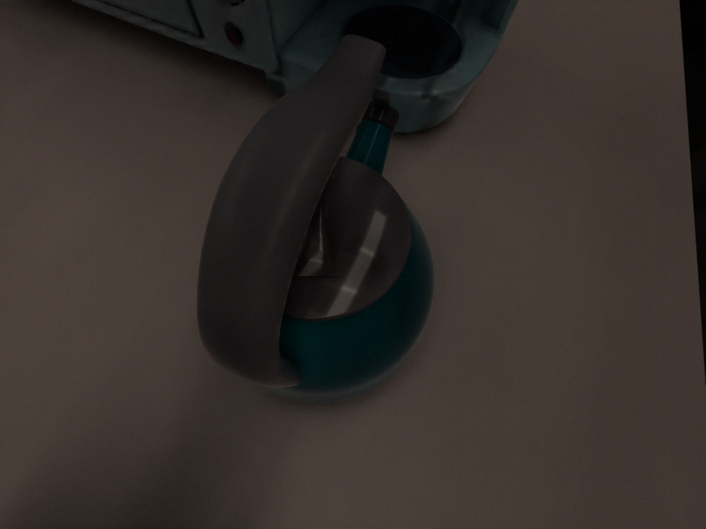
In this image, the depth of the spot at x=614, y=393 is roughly seventeen centimetres.
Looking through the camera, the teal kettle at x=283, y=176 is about six centimetres away.
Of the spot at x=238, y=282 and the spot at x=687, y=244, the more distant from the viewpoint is the spot at x=687, y=244.
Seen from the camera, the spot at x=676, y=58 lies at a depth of thirty centimetres.
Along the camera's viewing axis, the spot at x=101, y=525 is fourteen centimetres out.
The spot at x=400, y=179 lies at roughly twenty-two centimetres from the camera.
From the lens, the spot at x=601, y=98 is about twenty-seven centimetres away.
